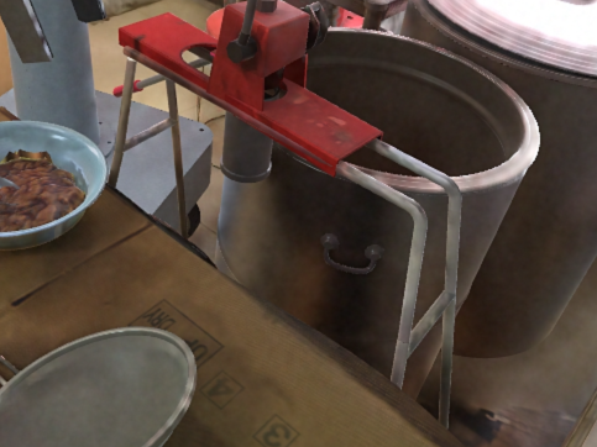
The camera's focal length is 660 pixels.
Range to the surface at (492, 103) in meters? Digits only.
Answer:
1.055
So how far away from us is the red noodle press at (244, 74) in this picture in meters? Digits only.
Answer:
0.672
i need the depth for the surface at (310, 441)
Report lengths in meters. Digits only.
Answer:
0.496
